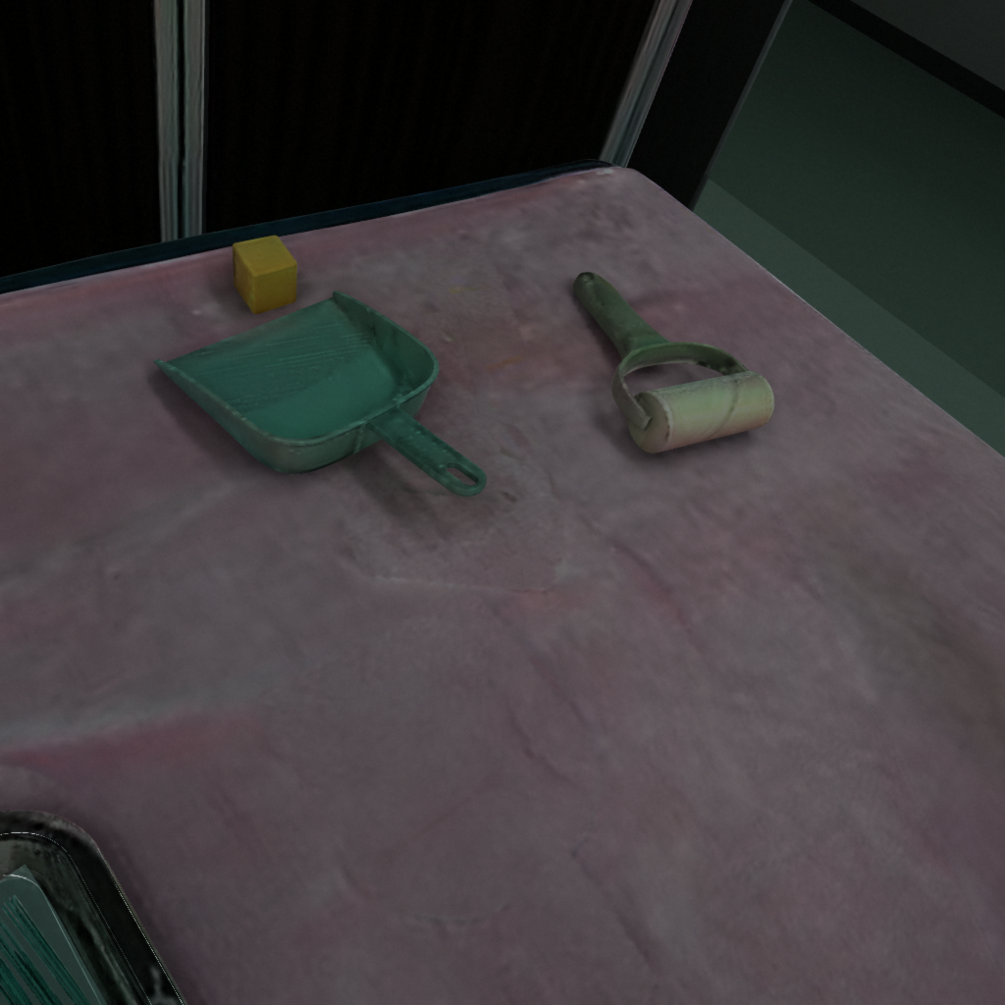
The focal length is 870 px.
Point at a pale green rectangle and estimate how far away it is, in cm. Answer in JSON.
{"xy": [50, 922], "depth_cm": 32.9}
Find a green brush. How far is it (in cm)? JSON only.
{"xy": [74, 995], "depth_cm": 31.3}
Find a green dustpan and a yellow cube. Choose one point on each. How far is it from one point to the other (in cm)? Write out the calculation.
Green dustpan: pixel (358, 365), depth ≈ 57.7 cm
Yellow cube: pixel (272, 267), depth ≈ 57.4 cm
Gap across the image ≈ 8.5 cm
Depth gap = 57.7 − 57.4 = 0.3 cm
Straight-line distance = √(gap across the image² + depth gap²) = √(8.5² + 0.3²) = 8.5 cm
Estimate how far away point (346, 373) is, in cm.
57.0
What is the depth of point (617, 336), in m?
0.652
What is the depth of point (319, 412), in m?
0.541
